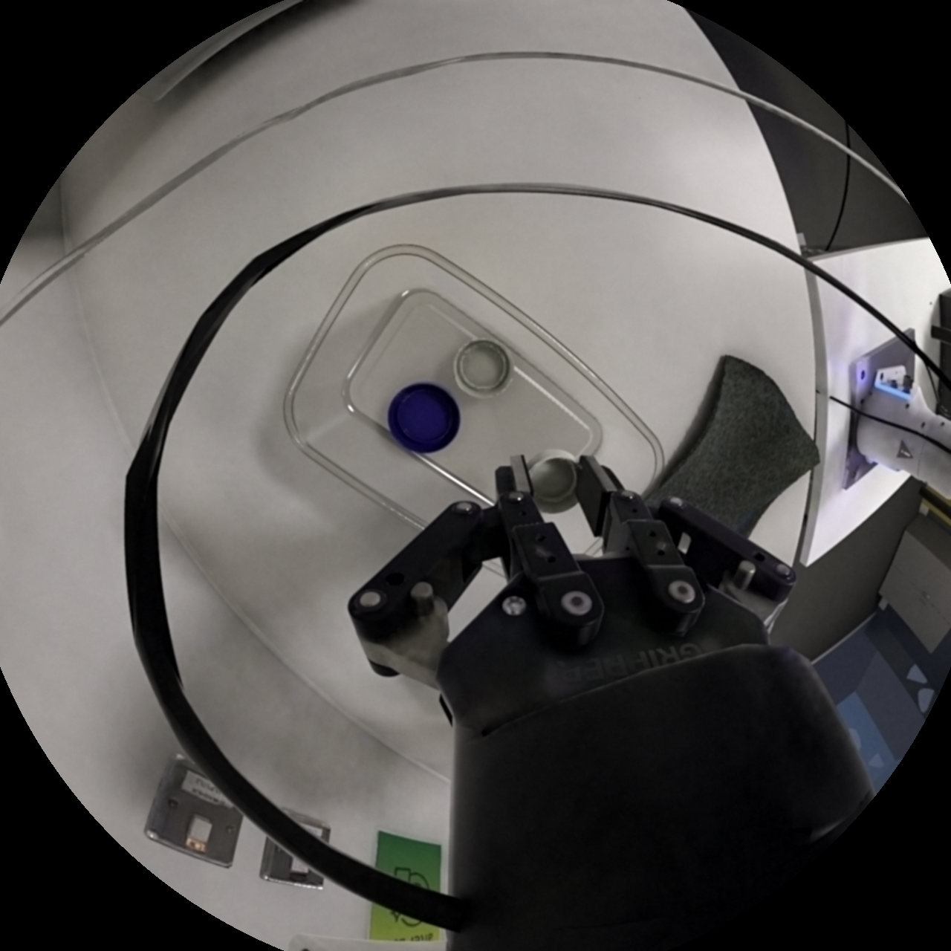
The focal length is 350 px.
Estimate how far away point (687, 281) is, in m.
0.17
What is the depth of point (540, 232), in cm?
16.0
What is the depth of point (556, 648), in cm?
6.7
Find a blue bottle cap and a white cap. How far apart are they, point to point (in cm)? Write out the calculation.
Blue bottle cap: pixel (435, 416), depth ≈ 20.3 cm
White cap: pixel (475, 372), depth ≈ 19.2 cm
Difference in the image plane ≈ 3.3 cm
Depth difference = 20.3 - 19.2 = 1.1 cm
Distance = sqrt(difference in the image plane^2 + depth difference^2) = sqrt(3.3^2 + 1.1^2) = 3.5 cm
